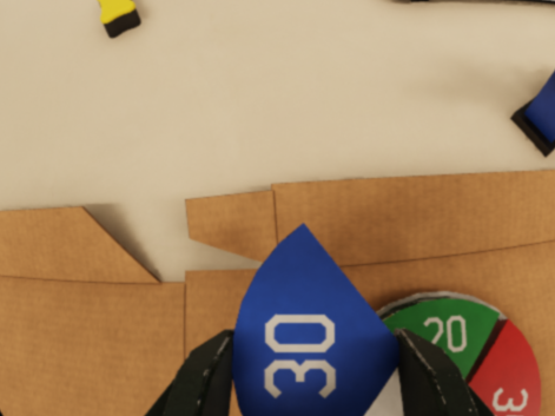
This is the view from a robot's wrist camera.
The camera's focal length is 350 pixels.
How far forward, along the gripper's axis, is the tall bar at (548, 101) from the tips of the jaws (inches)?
roughly 5 inches
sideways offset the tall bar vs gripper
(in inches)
right 6 inches
